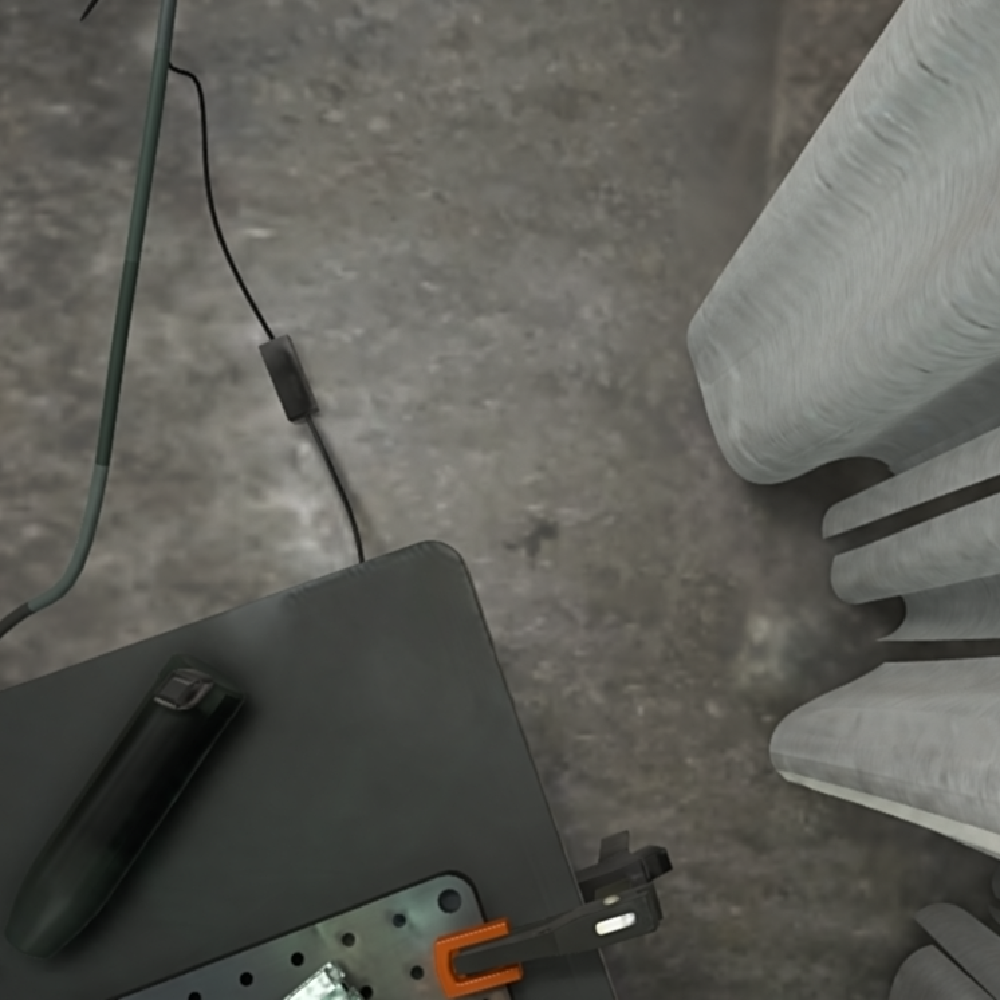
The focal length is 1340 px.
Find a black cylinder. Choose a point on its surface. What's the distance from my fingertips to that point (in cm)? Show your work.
Where the fingertips would meet: at (479, 558), depth ≈ 10.2 cm
Black cylinder: at (160, 750), depth ≈ 61.5 cm
Ahead = object depth - fingertip depth = 61.5 - 10.2 = 51.3 cm
Right of the fingertips ≈ -19.1 cm
Down from the fingertips ≈ 11.6 cm
Distance = sqrt(ahead^2 + right^2 + down^2) = sqrt(51.3^2 + (-19.1)^2 + 11.6^2) = 56.0 cm
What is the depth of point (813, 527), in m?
1.463
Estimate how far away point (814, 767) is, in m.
1.225
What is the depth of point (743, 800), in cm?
143.1
